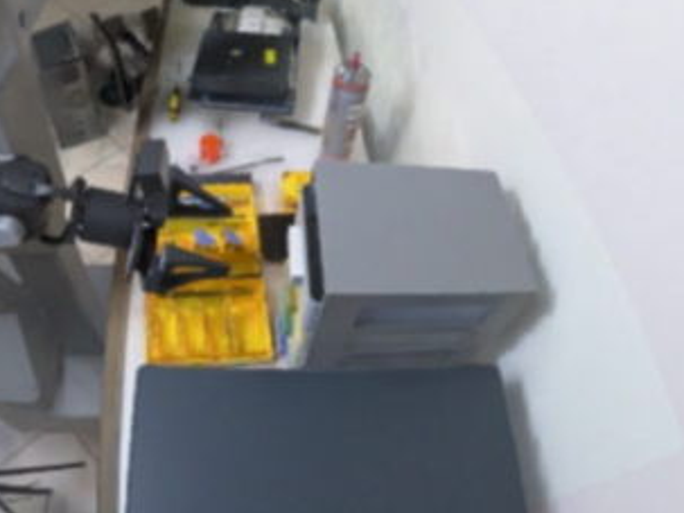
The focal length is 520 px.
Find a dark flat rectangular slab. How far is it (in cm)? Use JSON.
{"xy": [342, 502], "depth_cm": 38.1}
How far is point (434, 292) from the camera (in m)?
0.40
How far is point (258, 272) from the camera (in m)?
0.67
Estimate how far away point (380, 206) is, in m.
0.45
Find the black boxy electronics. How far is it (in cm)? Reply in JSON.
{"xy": [231, 71], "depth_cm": 81.1}
